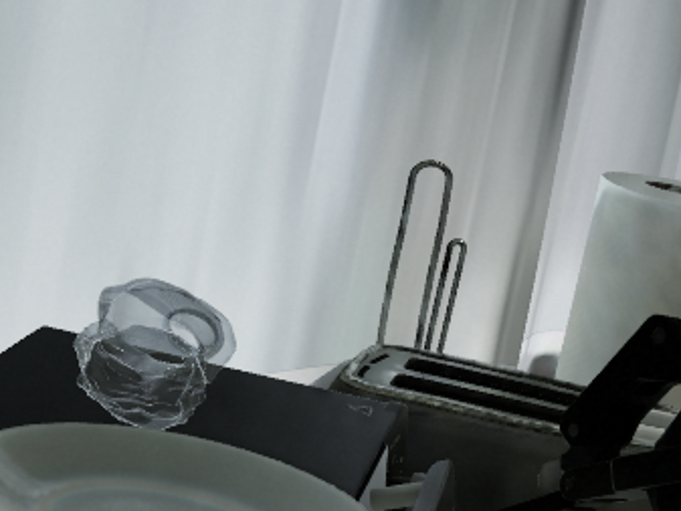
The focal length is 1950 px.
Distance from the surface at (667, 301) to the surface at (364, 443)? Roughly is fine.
52cm

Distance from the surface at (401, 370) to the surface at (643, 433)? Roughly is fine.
15cm

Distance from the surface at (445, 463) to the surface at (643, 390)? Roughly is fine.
23cm

